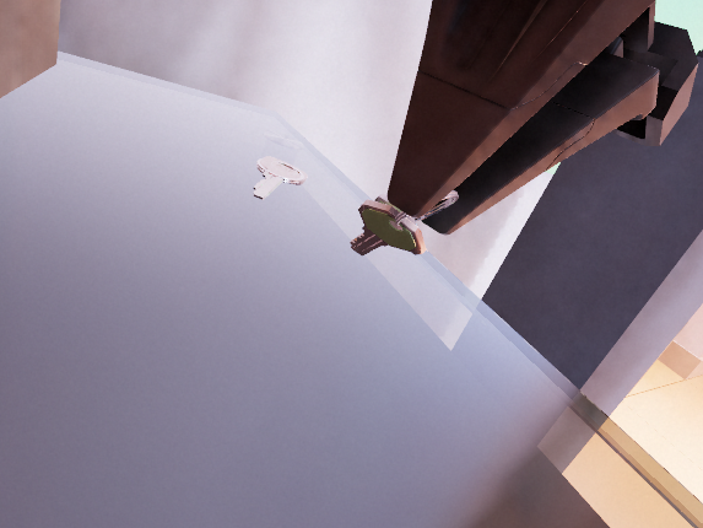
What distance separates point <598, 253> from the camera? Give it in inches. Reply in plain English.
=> Point <598, 253> sits about 16.4 in away.
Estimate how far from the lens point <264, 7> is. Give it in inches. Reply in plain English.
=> I'd say 13.8 in.
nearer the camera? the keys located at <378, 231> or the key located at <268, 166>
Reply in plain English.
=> The keys is nearer the lens.
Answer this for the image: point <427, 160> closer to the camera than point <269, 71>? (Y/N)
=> Y
